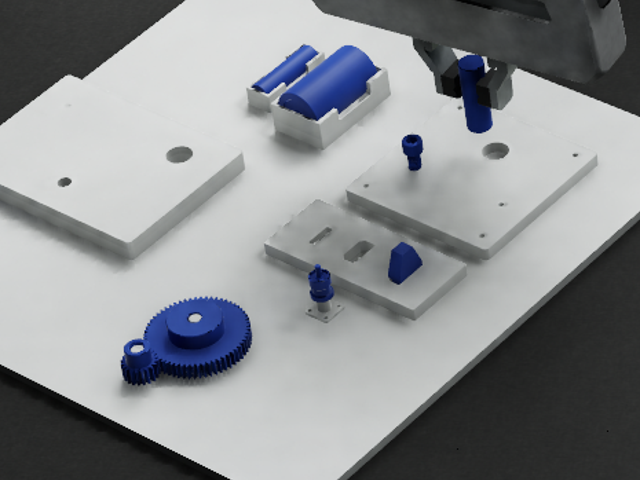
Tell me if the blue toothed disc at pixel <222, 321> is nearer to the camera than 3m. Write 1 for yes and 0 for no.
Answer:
1
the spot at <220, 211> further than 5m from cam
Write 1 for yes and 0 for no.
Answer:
0
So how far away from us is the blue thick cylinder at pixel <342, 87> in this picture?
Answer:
2.45m
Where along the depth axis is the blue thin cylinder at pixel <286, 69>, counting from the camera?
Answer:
2.49m
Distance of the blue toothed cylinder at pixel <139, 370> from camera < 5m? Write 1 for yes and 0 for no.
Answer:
1
